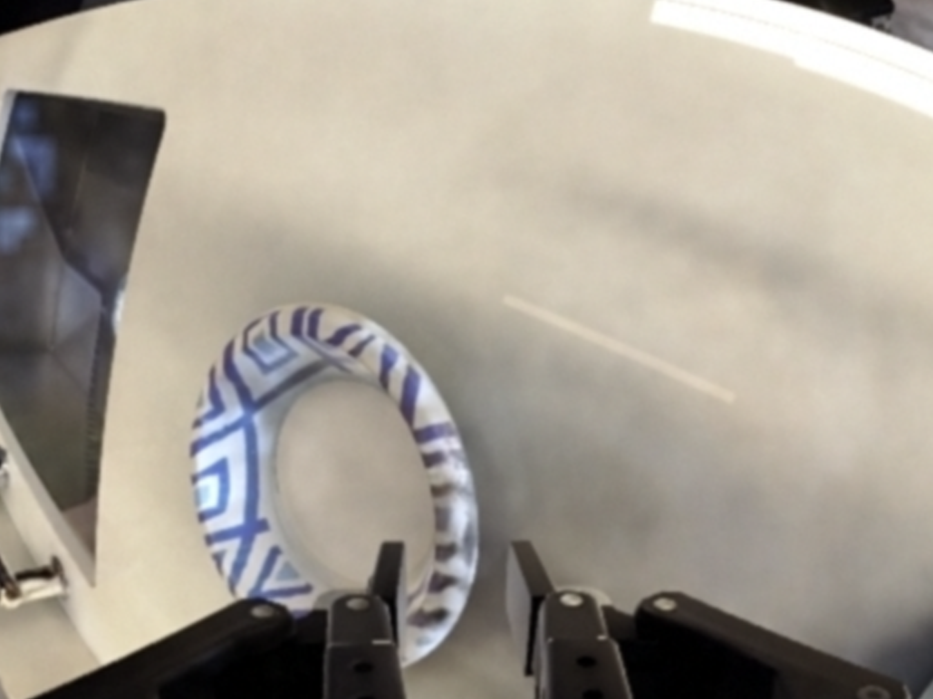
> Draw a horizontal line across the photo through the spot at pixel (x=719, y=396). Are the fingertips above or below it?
Below
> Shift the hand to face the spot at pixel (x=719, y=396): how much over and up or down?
85 millimeters right / 47 millimeters up
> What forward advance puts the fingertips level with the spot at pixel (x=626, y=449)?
32 millimeters
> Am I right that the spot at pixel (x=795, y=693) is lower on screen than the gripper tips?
Yes
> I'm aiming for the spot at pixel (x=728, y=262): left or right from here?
Right
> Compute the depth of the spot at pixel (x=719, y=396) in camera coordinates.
164 millimeters
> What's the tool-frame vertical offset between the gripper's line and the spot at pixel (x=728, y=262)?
89 millimeters up
